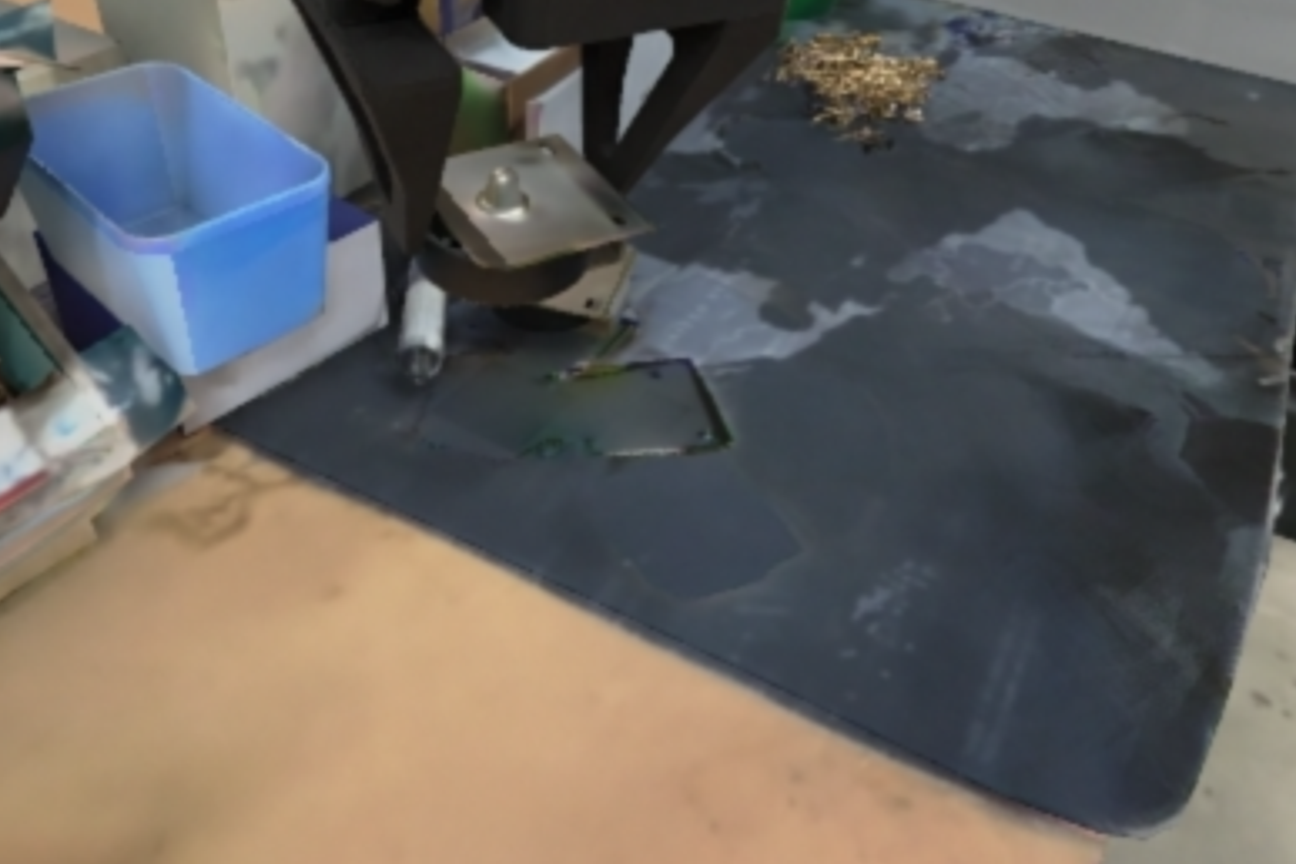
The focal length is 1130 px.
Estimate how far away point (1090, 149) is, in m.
0.614
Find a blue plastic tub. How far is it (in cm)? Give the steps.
Location: (149, 209)
Endpoints: (53, 87), (311, 320)
Size in pixels = √((311 − 53)² + (320 − 87)²) = 348 px
Actual size ≈ 12.0 cm
Depth = focal length × actual size ÷ size in pixels = 1130 × 12.0 ÷ 348 = 39.0 cm
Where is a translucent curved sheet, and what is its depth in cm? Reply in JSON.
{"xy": [1280, 31], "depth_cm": 68.8}
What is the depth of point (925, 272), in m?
0.511
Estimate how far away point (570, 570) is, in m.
0.365
